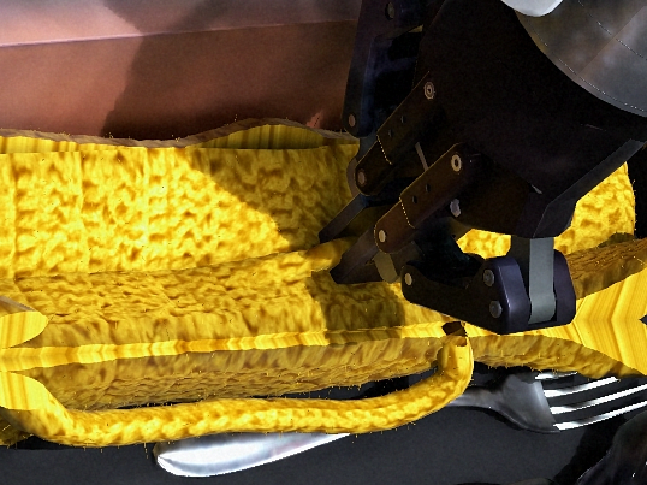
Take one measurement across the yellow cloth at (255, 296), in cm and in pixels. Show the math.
Physical size ≈ 10.8 cm
Edges: (242, 119), (266, 434)
Size in the image = √((266 - 242)² + (434 - 119)²) = 316 px
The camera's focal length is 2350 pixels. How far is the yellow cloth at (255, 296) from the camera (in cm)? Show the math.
Depth = focal length · physical size / size in the image = 2350 · 10.8 / 316 = 80.3 cm
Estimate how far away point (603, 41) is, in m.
0.62
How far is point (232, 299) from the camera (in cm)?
78.0
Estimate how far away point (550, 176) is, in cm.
68.3
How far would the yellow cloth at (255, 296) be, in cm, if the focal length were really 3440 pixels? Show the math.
Depth = focal length · physical size / size in the image = 3440 · 10.8 / 316 = 117.6 cm
